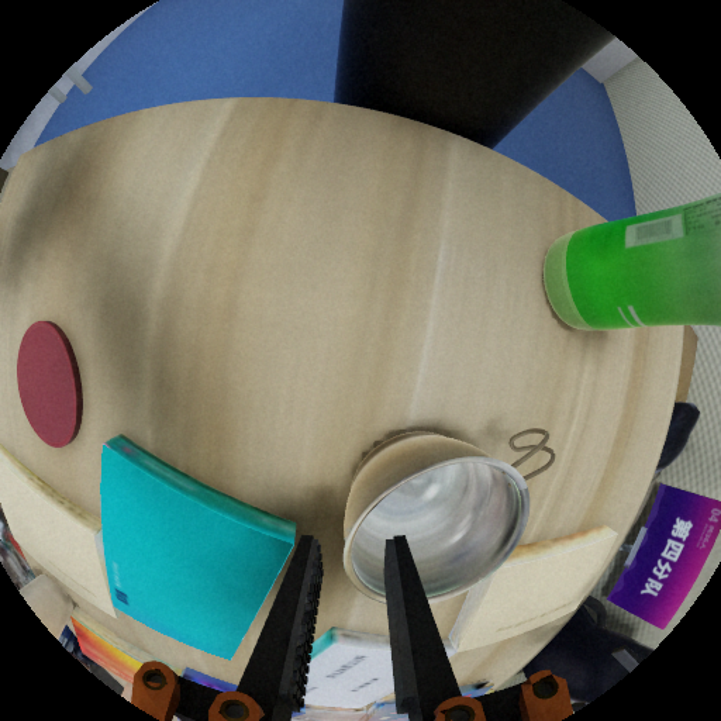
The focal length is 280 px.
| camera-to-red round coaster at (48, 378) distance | 0.110m. |
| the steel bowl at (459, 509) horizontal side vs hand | Right. |
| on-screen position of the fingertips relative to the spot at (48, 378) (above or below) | Below. |
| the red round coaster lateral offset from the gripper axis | Left 0.212m. |
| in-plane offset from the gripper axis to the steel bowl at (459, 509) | Right 0.061m, then down 0.016m. |
